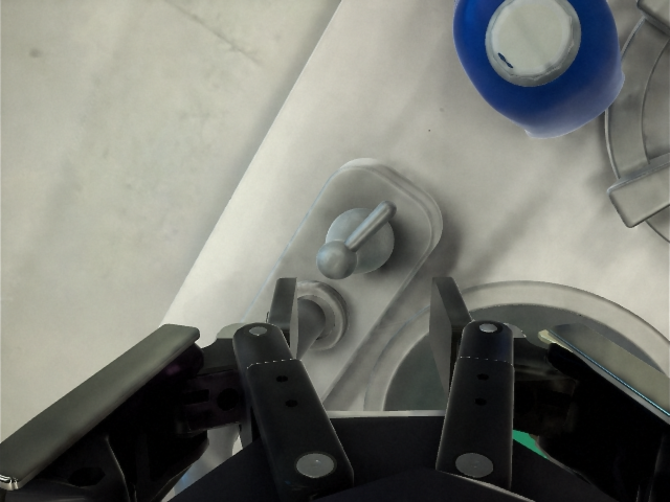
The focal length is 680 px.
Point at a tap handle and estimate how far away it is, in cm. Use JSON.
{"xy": [372, 231], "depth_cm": 25.9}
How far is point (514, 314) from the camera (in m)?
0.362
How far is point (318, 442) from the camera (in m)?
0.112
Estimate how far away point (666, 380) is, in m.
0.136
